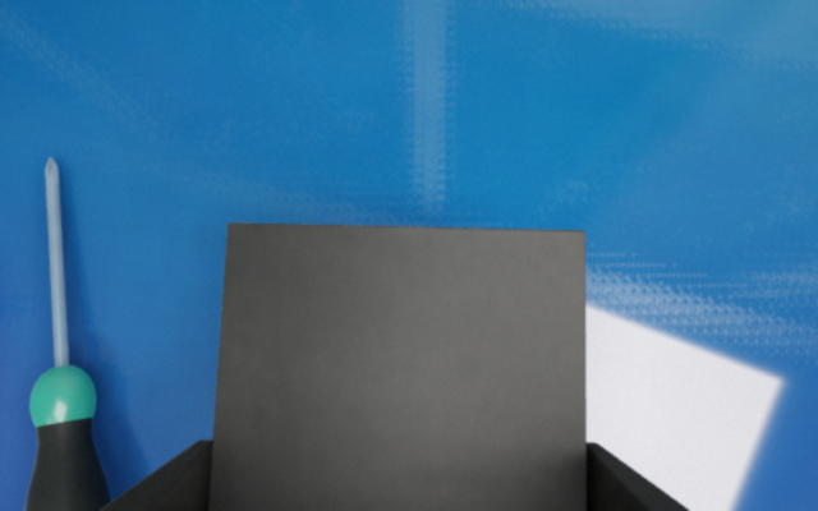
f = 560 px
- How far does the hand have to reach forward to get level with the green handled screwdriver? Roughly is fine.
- Close to 5cm.
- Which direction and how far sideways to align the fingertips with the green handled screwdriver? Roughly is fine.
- 10cm left to line up with the green handled screwdriver.
